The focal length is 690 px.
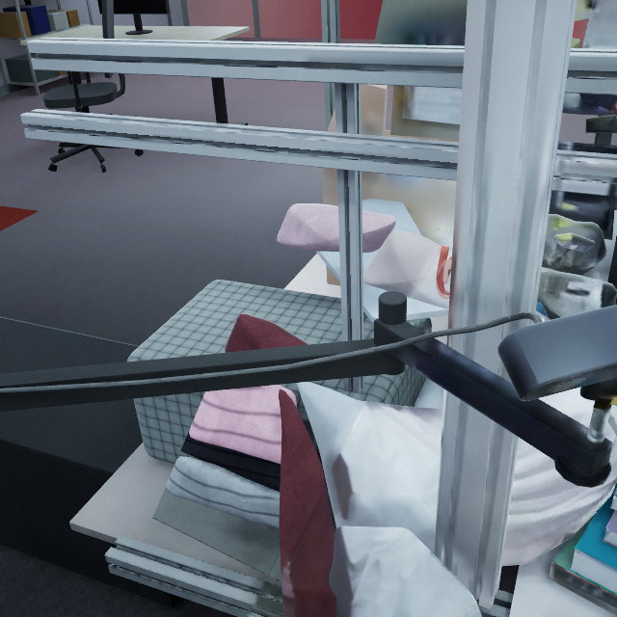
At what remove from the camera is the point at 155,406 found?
124.0cm

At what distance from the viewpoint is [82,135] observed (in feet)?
3.249

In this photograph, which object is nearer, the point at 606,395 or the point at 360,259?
the point at 606,395

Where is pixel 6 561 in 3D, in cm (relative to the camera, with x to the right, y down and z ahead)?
(-79.4, 66.5, 180.6)

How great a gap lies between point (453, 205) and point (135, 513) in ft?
3.310

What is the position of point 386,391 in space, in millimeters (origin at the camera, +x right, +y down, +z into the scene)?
(124, 133, 1096)

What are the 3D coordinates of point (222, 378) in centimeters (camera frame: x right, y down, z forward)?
(-7.4, 6.0, 58.9)

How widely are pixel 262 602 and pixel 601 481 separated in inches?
28.43

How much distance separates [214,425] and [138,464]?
0.433 m

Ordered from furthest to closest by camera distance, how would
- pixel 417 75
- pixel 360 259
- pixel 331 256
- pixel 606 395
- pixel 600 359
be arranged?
1. pixel 331 256
2. pixel 360 259
3. pixel 417 75
4. pixel 606 395
5. pixel 600 359

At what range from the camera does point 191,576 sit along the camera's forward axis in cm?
108.3

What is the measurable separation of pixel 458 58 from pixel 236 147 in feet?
1.028

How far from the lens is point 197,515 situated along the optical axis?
3.956ft

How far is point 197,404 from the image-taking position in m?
1.193

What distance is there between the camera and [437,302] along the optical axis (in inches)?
41.68

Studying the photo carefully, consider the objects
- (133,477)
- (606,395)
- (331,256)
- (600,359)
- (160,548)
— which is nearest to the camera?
(600,359)

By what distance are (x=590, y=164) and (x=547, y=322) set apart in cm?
44.5

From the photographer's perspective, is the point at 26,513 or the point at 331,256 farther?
the point at 26,513

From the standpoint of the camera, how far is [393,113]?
71.93 inches

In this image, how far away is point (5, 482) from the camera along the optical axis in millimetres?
1668

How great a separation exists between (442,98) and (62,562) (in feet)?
5.011

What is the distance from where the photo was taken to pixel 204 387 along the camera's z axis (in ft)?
1.941

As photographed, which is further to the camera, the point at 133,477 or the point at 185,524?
the point at 133,477
